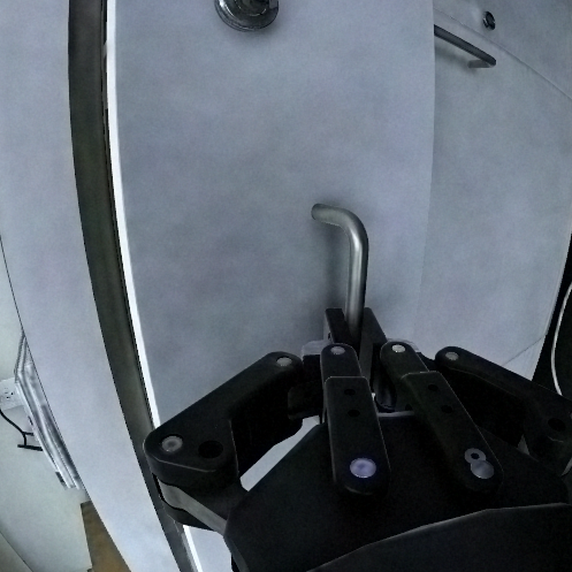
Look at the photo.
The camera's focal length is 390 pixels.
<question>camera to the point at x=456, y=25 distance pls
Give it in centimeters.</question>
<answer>26.8 centimeters</answer>
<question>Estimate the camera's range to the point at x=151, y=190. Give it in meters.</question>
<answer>0.121 meters</answer>
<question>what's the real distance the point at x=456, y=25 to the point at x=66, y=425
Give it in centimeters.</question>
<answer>41.6 centimeters</answer>
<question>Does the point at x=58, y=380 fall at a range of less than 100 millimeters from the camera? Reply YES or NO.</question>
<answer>NO</answer>
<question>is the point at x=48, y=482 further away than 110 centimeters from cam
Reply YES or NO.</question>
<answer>NO</answer>
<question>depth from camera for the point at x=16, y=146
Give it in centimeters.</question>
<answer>12.7 centimeters</answer>
